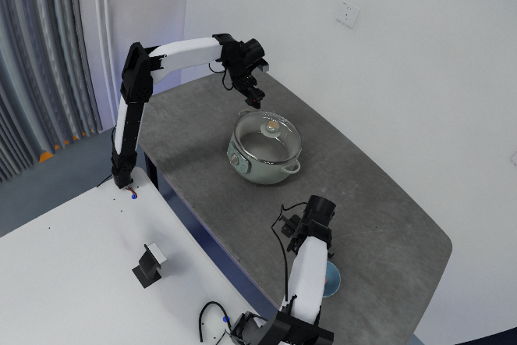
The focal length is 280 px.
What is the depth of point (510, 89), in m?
0.586
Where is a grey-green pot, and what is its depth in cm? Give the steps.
Location: (243, 163)
Edges: (227, 152), (298, 170)
Size in pixels = √((298 - 227)² + (170 - 152)²) = 73 px
Physical size ≈ 24.7 cm
Distance = focal length × physical size / size in pixels = 280 × 24.7 / 73 = 94.7 cm
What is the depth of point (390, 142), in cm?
106.3
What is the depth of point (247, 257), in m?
0.808
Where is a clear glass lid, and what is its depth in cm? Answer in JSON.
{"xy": [266, 144], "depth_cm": 88.4}
